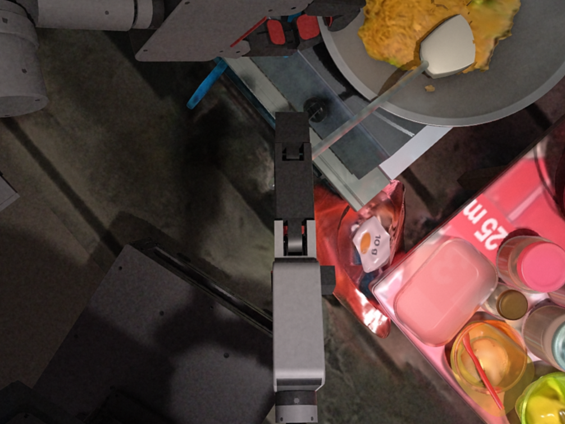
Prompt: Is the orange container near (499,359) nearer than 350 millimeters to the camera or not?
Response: Nope

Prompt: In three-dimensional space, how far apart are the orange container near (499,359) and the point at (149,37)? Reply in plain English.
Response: Roughly 772 millimeters in a straight line.

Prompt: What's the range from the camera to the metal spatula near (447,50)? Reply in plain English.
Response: 664 millimeters.

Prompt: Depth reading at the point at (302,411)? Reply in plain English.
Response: The point at (302,411) sits about 434 millimeters away.

